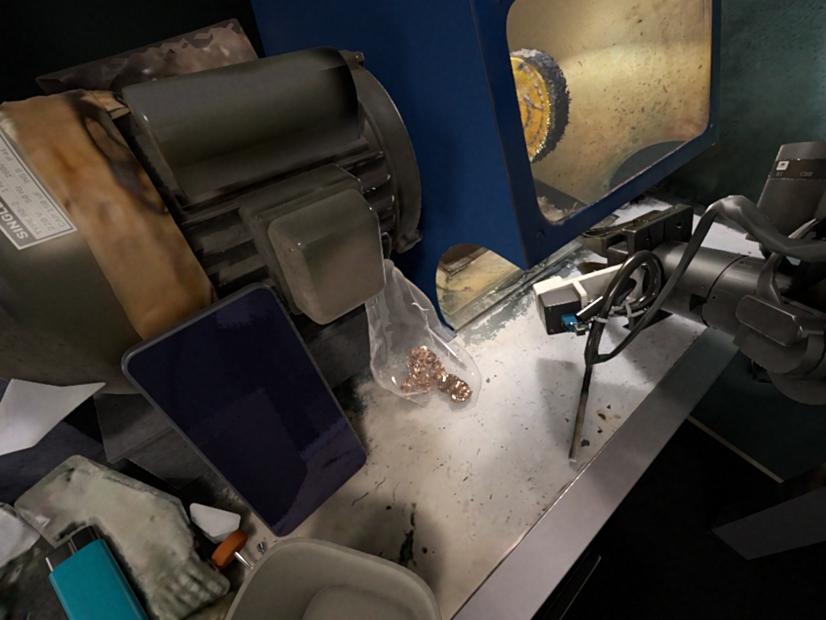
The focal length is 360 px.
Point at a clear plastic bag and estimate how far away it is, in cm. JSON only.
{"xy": [407, 320], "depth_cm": 27.4}
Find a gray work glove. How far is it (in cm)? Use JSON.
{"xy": [150, 552], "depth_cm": 21.9}
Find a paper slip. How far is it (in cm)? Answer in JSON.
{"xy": [39, 401], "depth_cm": 18.1}
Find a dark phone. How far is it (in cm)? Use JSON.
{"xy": [306, 446], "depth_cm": 24.6}
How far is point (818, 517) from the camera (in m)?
0.427
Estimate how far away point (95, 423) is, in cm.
30.7
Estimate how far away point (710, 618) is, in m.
0.509
